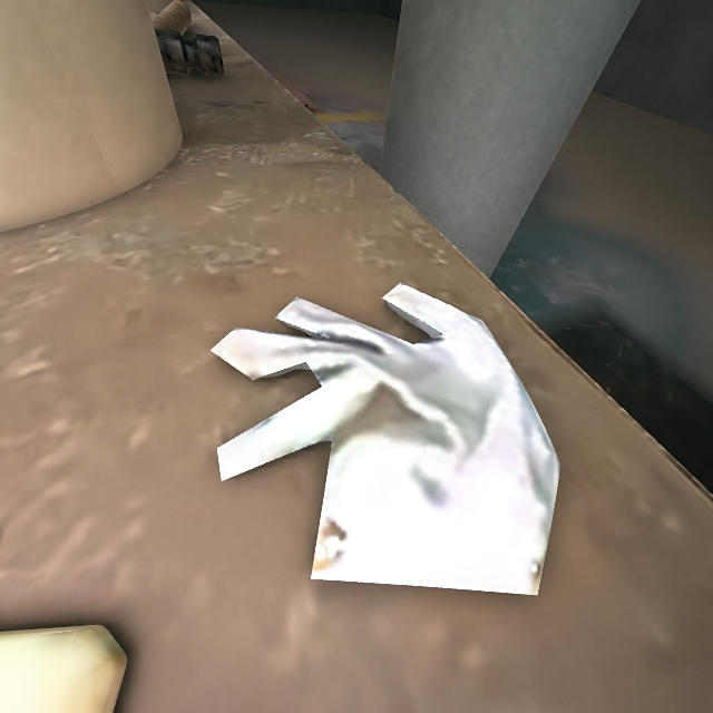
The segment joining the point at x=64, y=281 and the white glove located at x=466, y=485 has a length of 17.1 centimeters.
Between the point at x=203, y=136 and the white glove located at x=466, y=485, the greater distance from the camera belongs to the point at x=203, y=136.
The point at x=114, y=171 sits 16.2 centimeters from the camera.
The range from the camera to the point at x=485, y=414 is 8.8 centimeters.
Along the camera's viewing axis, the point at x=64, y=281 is 12.6 centimeters out.
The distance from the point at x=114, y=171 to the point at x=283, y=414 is 17.5 centimeters.
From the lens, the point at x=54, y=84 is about 12.8 centimeters away.
